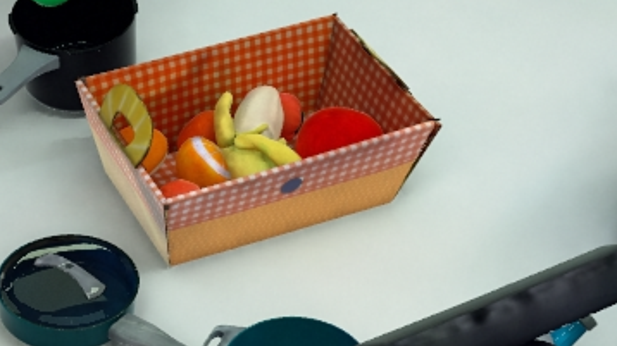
**Question:** distance camera the round pan seen at (40, 291)
Reply in plain English.
**Answer:** In this image, the depth of the round pan seen at (40, 291) is roughly 1.38 m.

**Question:** camera to the small pan seen at (118, 331) distance pls
Reply in plain English.
**Answer:** Relative to the camera, the small pan seen at (118, 331) sits at a depth of 1.37 m.

**Question:** Work out which of the surface at (405, 345) and the surface at (598, 228) is closer to the camera. Reply in plain English.
**Answer:** Looking at the surface at (405, 345) and the surface at (598, 228), what sits nearer the lens is the surface at (405, 345).

**Question:** What's the distance between the small pan seen at (118, 331) and the round pan seen at (40, 291)? Reply in plain English.
**Answer:** The distance separating the small pan seen at (118, 331) and the round pan seen at (40, 291) is roughly 0.07 m.

**Question:** What's the depth to the surface at (164, 240)? Reply in plain English.
**Answer:** Relative to the camera, the surface at (164, 240) sits at a depth of 1.43 m.

